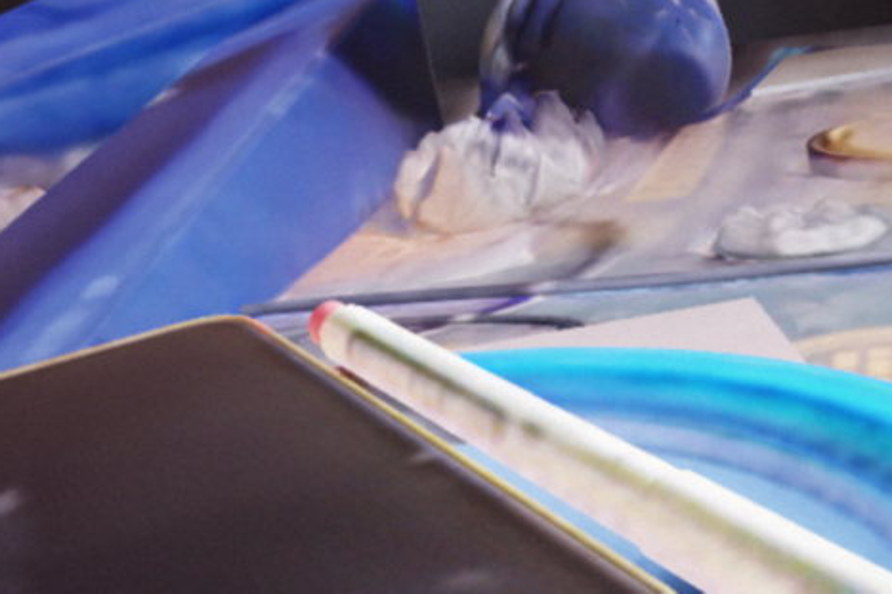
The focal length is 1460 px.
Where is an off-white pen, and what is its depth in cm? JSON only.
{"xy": [742, 541], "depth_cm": 15.7}
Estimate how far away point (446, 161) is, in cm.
133.5
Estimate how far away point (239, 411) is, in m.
0.213
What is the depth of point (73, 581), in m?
0.167
